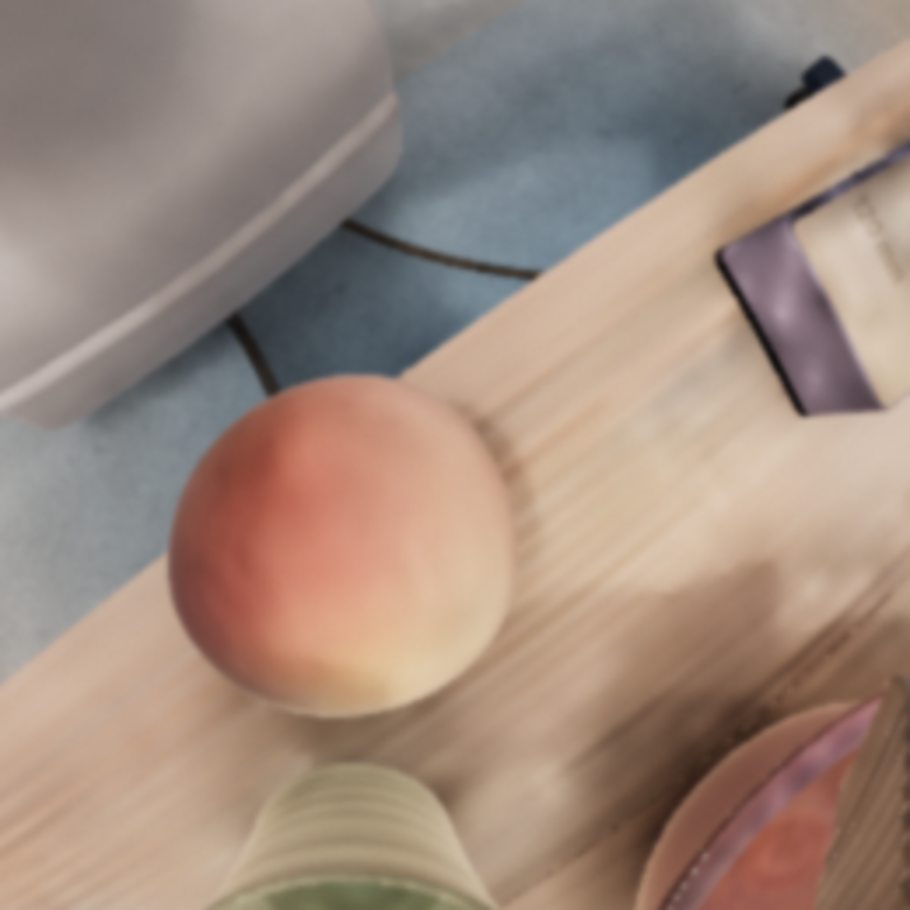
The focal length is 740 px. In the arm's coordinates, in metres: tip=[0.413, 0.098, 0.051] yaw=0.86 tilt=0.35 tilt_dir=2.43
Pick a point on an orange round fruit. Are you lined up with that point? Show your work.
Orange round fruit: at (302, 537)
Going straight down, the gripper lands at: (329, 656)
Error right in the picture ≈ -0.004 m
Error up in the picture ≈ 0.022 m
Picture right, in the arm's axes = (cos(yaw), sin(yaw)) = (cos(0.86), sin(0.86)) = (0.652, 0.758)
Picture up, in the arm's axes = (-sin(yaw), cos(yaw)) = (-0.758, 0.652)
Move = error right × picture right + error up × picture up = -0.004 × (0.652, 0.758) + 0.022 × (-0.758, 0.652) = (-0.019, 0.011) m
Target = tip + move = (0.413, 0.098) + (-0.019, 0.011) = (0.394, 0.109) m
Length of the move = √((-0.019)² + 0.011²) = 0.022 m
Lined up (within 0.02 m)? 0.022 ≥ 0.02, so no
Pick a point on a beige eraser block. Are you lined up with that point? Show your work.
Beige eraser block: at (876, 334)
Going straight down, the gripper lands at: (329, 656)
Error right in the picture ≈ 0.136 m
Error up in the picture ≈ 0.071 m
Picture right, in the arm's axes = (cos(yaw), sin(yaw)) = (cos(0.86), sin(0.86)) = (0.652, 0.758)
Picture up, in the arm's axes = (-sin(yaw), cos(yaw)) = (-0.758, 0.652)
Move = error right × picture right + error up × picture up = 0.136 × (0.652, 0.758) + 0.071 × (-0.758, 0.652) = (0.035, 0.149) m
Target = tip + move = (0.413, 0.098) + (0.035, 0.149) = (0.448, 0.247) m
Length of the move = √(0.035² + 0.149²) = 0.153 m
Lined up (within 0.02 m)? 0.153 ≥ 0.02, so no
